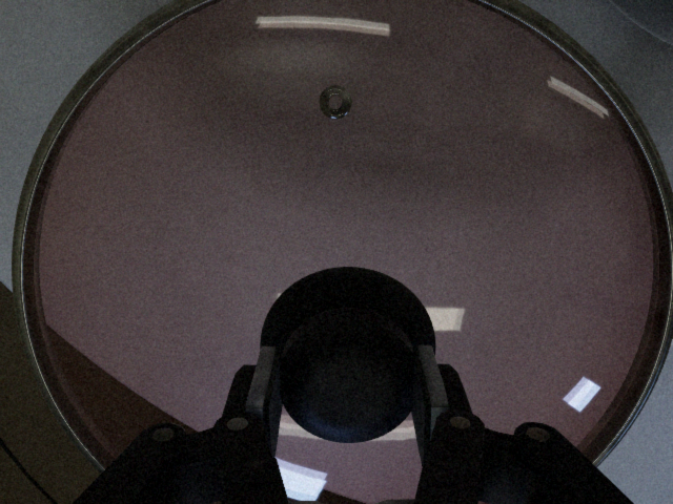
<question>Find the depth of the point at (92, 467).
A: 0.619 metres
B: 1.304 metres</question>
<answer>B</answer>
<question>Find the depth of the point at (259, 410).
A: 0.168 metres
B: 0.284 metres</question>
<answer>A</answer>
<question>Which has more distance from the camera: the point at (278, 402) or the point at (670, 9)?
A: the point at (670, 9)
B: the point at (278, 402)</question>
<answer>A</answer>
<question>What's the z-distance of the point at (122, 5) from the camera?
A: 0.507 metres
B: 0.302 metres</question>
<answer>B</answer>
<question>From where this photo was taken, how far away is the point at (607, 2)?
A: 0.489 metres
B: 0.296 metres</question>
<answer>B</answer>
